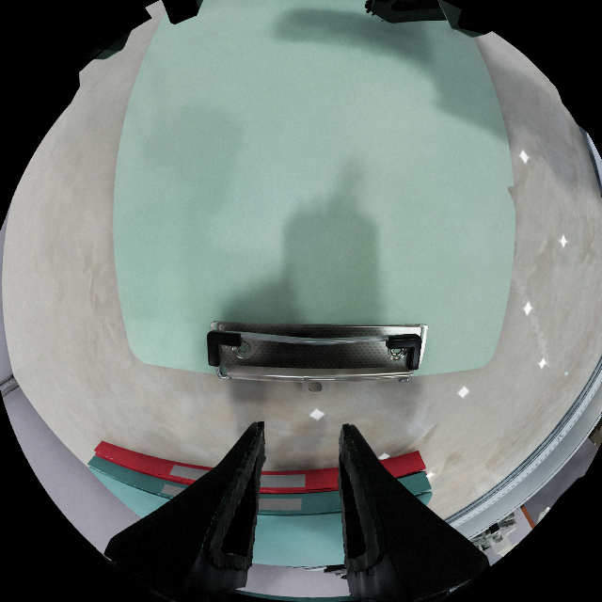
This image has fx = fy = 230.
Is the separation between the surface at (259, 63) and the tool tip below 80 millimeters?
no
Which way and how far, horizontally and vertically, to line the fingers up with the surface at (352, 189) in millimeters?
right: 19 millimeters and up: 100 millimeters
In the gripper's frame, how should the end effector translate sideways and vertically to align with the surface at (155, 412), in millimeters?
left: 104 millimeters and down: 30 millimeters
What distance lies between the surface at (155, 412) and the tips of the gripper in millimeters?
~111 millimeters
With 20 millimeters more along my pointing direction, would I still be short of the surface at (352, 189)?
yes
